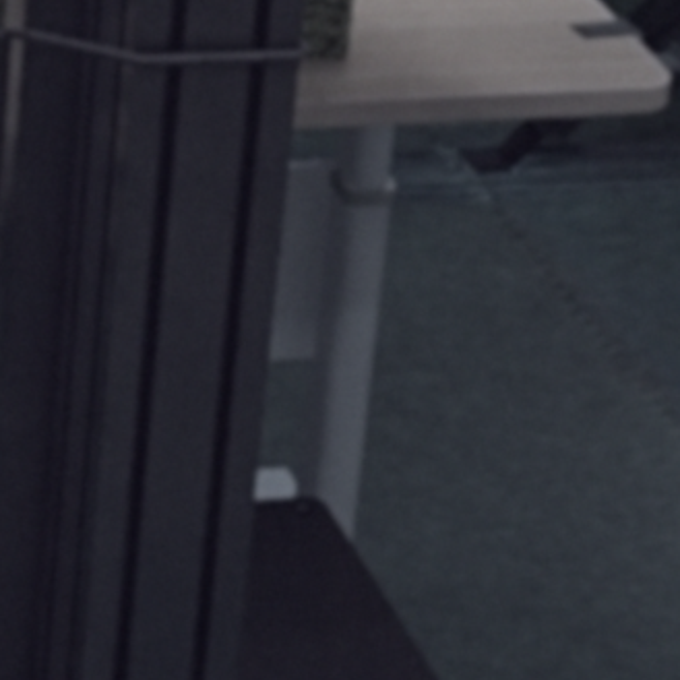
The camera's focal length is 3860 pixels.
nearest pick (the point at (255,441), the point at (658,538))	the point at (255,441)
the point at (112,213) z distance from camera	1.80 m
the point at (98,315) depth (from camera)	1.83 m
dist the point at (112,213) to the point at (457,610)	1.25 m
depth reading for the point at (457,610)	3.00 m
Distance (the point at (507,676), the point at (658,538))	0.27 m
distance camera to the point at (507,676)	2.92 m
